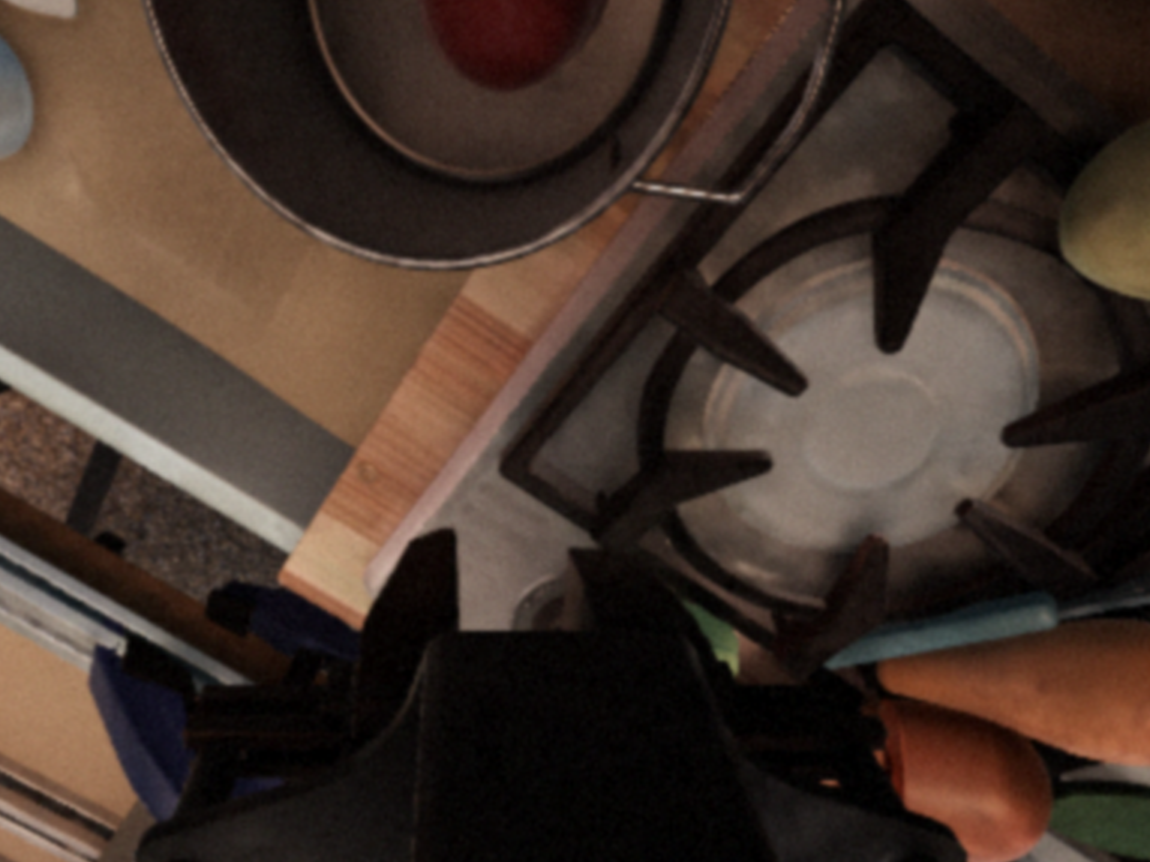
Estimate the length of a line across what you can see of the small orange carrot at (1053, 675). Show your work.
Real span ≈ 2.7 cm
Edges: (1053, 628), (1053, 744)
Span in pixels = 744 - 628 = 116 px
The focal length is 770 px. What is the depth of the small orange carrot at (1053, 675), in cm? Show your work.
Depth = focal length · real span / span in pixels = 770 · 2.7 / 116 = 17.9 cm
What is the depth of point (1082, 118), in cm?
15.6
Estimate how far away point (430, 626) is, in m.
0.11
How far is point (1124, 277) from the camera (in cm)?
13.8
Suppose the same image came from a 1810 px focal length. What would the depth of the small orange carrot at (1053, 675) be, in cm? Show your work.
Depth = focal length · real span / span in pixels = 1810 · 2.7 / 116 = 42.1 cm
